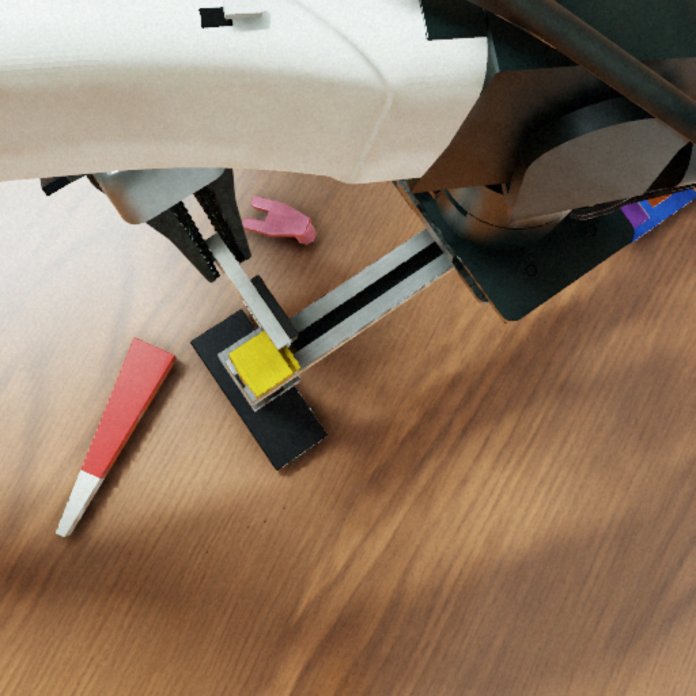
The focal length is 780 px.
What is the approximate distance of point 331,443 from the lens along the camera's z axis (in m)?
0.514

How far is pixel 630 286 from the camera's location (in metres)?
0.555

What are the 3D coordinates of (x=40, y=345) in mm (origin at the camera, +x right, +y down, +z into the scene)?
(-198, -1, 503)

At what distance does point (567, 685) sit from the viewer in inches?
19.95

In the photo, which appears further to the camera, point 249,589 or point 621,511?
point 621,511

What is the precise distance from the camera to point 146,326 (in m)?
0.512

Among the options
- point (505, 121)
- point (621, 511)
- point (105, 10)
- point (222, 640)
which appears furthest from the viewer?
point (621, 511)

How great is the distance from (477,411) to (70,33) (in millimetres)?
435

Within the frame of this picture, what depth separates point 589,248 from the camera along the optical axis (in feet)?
1.062

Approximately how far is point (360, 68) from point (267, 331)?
0.234 metres

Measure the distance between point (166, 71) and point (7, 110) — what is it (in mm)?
28

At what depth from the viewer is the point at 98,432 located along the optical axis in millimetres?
484

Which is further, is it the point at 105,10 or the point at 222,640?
the point at 222,640

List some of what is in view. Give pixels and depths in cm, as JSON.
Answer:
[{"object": "pink forked block", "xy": [277, 215], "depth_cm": 52.0}, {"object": "slider", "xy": [265, 375], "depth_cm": 35.9}, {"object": "wedge", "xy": [128, 401], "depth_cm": 48.9}, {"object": "small flat bar", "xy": [265, 318], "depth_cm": 36.3}]

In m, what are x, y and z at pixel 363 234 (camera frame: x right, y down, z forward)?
(0.011, -0.078, 0.538)

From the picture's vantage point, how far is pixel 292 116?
14.7cm

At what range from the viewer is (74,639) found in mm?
478

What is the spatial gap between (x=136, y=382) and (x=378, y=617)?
21.5cm
